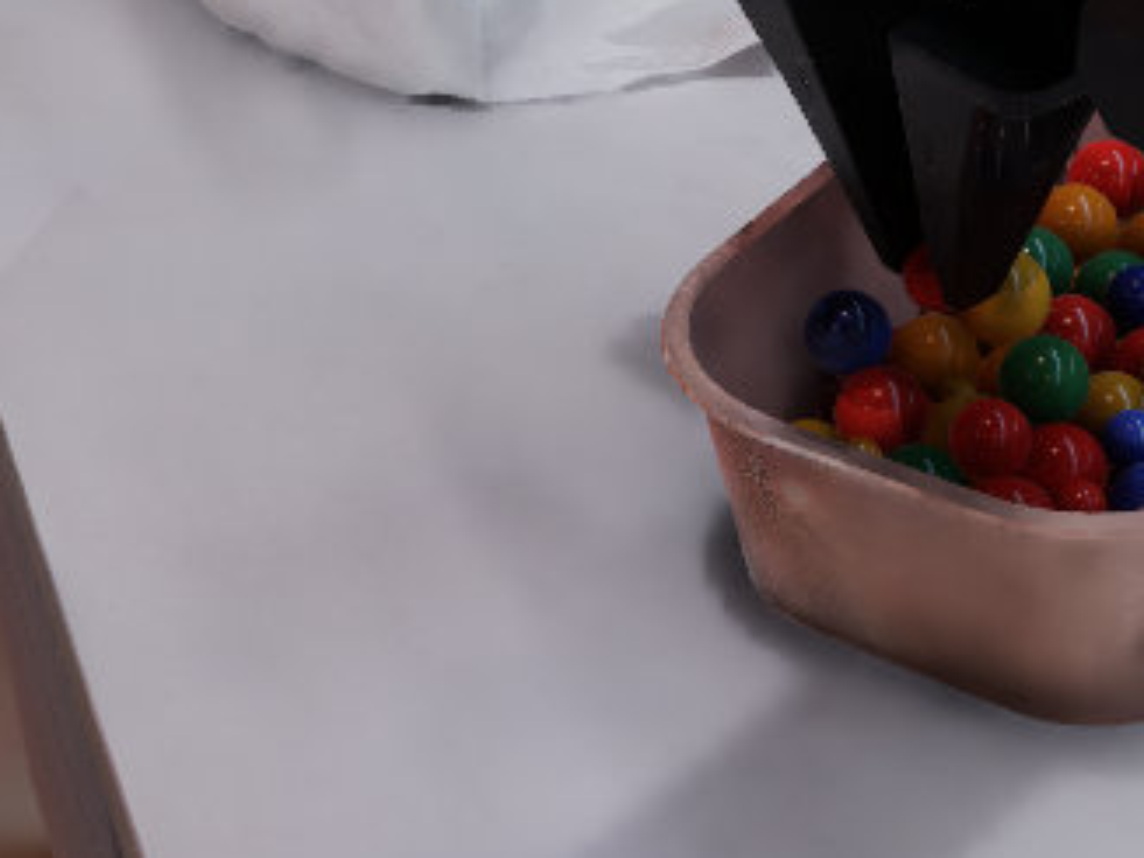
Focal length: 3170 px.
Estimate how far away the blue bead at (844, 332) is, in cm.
59.0
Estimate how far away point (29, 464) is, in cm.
62.3
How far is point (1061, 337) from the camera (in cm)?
59.2
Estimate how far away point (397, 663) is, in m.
0.57
